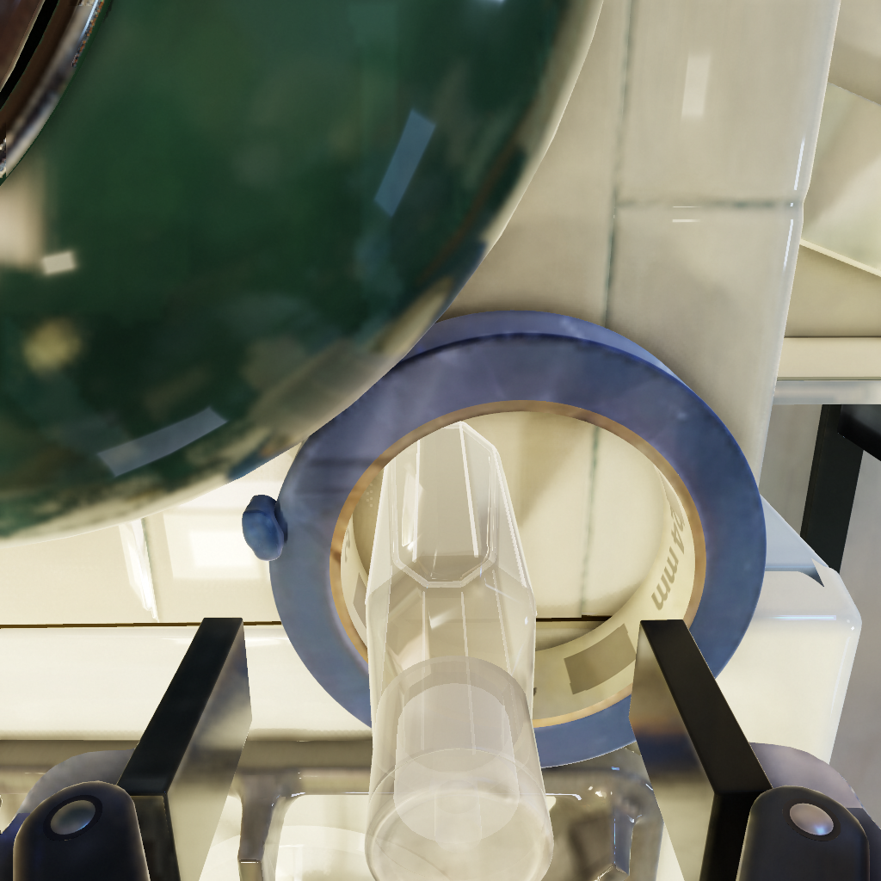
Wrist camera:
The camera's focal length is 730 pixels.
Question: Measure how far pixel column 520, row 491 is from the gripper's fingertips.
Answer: 58 millimeters

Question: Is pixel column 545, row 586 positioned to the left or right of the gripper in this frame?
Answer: right

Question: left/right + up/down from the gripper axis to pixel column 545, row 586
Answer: right: 27 millimeters, down: 20 millimeters

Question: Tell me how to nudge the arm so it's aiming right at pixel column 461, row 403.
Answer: right: 4 millimeters, up: 38 millimeters

